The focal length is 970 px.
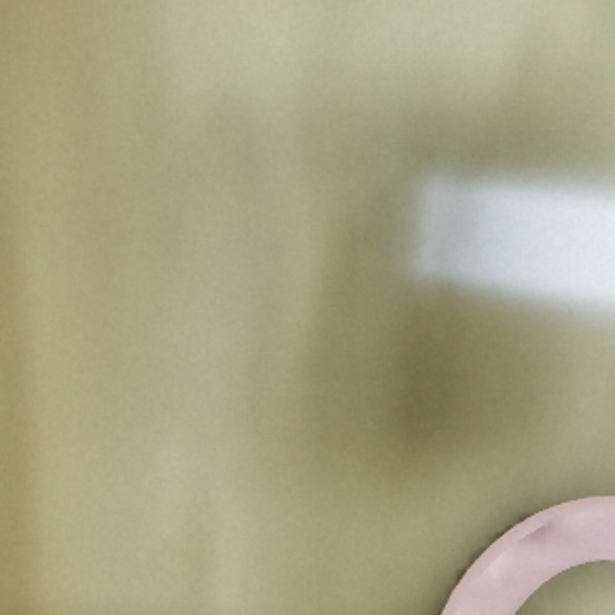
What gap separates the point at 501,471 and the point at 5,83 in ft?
0.254

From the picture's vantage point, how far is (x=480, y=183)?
0.121 m

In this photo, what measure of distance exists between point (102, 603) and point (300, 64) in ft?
0.237

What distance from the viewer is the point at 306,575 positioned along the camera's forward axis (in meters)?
0.122

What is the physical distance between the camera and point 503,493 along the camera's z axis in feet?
0.390

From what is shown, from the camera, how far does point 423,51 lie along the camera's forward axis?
0.404 feet

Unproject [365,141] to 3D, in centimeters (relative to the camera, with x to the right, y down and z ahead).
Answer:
(0.8, -2.0, 12.4)

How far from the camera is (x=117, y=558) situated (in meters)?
0.126

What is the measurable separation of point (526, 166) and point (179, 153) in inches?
1.69

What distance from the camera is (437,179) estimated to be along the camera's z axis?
0.122 m

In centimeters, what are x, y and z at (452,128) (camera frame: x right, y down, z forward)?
(1.8, -2.2, 12.2)

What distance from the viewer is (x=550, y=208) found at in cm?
12.0

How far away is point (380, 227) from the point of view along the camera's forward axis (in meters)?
0.123

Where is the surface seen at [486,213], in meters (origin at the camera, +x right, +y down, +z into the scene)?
(0.022, -0.012, 0.121)

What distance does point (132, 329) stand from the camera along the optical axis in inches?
4.99
